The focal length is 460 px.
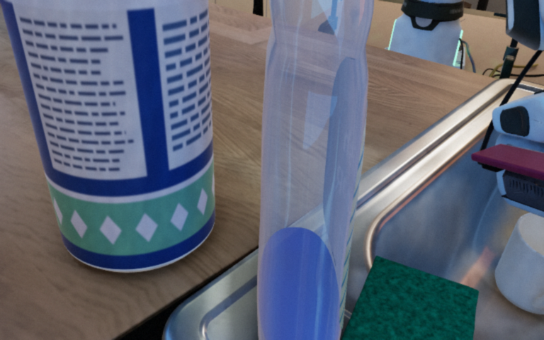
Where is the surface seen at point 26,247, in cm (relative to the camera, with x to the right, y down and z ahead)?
(-16.3, 5.1, 30.7)

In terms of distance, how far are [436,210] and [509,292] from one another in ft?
0.592

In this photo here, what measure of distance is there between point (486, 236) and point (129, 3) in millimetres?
525

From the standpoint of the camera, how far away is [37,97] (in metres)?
0.232

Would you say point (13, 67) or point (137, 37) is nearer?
point (137, 37)

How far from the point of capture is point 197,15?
0.235m

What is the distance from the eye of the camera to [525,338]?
491 mm

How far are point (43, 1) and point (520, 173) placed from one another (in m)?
0.297

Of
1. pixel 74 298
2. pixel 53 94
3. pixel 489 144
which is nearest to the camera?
pixel 53 94

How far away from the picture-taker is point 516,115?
0.352m

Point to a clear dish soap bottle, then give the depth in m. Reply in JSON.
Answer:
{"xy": [302, 202], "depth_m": 0.159}

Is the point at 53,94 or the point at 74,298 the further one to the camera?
the point at 74,298

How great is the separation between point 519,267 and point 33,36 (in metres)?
0.498

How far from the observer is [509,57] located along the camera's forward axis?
85.6 centimetres

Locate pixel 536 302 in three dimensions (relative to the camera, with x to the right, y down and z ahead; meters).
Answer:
(0.278, 0.139, 0.486)

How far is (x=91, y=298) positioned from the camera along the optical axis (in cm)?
27.2

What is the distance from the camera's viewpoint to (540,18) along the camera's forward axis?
12.69 inches

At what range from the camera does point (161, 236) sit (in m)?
0.276
